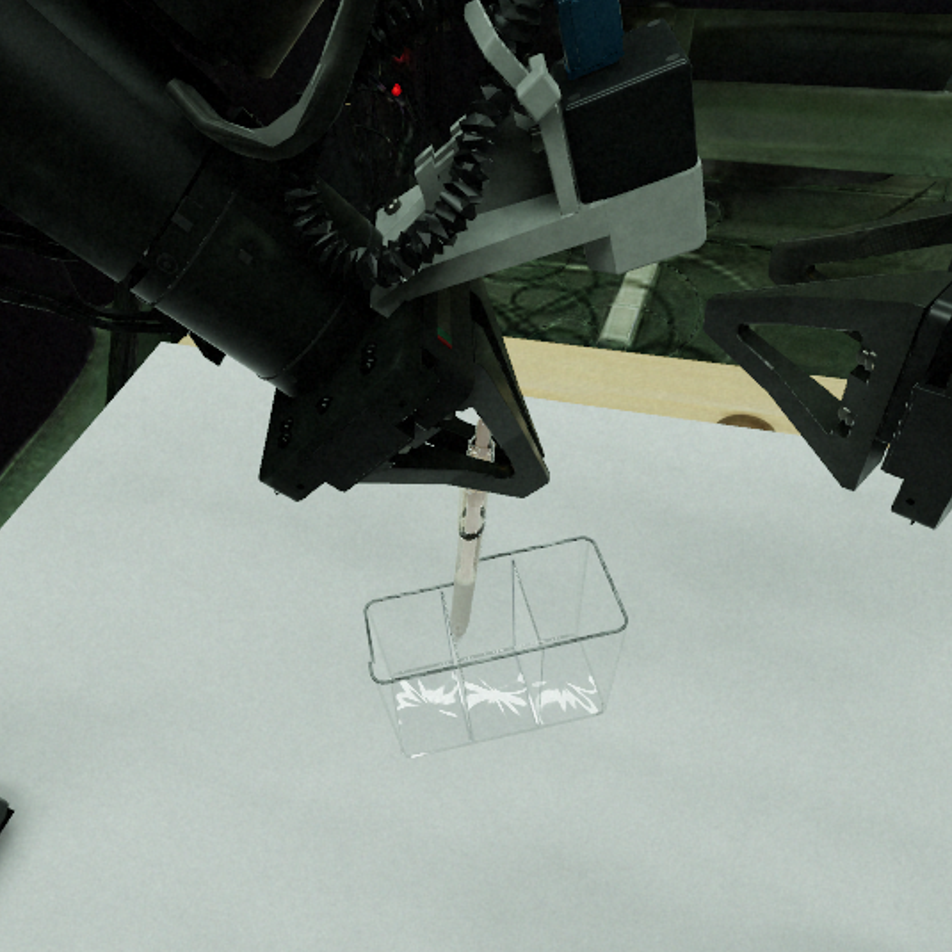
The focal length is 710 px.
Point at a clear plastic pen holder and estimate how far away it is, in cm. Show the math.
Pixel: (550, 662)
Edges: (370, 675), (628, 616)
Size in pixels = √((628 − 370)² + (675 − 616)²) = 265 px
Actual size ≈ 13.8 cm
Depth = focal length × actual size / size in pixels = 710 × 13.8 / 265 = 37.0 cm
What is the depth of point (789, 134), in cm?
152.1
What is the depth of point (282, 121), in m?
0.155
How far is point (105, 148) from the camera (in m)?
0.160
